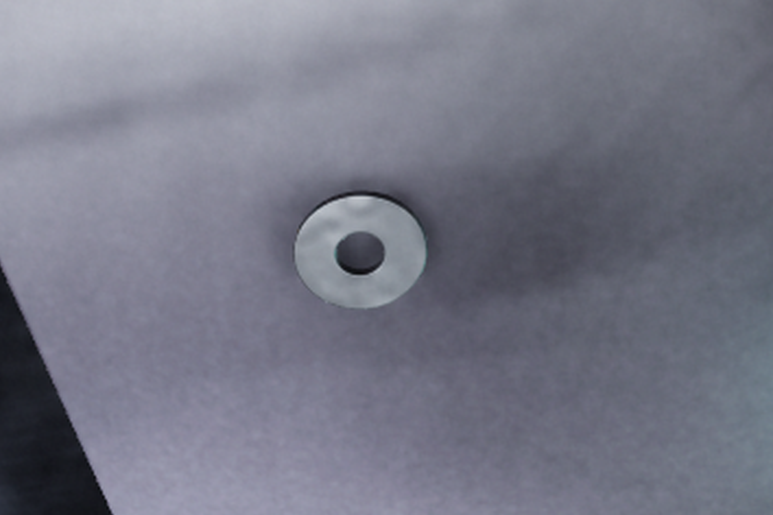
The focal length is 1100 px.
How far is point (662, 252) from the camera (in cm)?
16.1
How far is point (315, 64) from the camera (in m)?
0.150
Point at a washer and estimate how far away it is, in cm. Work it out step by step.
Pixel: (346, 212)
Opposite edges: (293, 249), (427, 249)
Apparent size = 427 - 293 = 134 px
Physical size: about 2.0 cm
Depth = focal length * physical size / apparent size = 1100 * 2.0 / 134 = 16.4 cm
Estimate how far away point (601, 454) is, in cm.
18.0
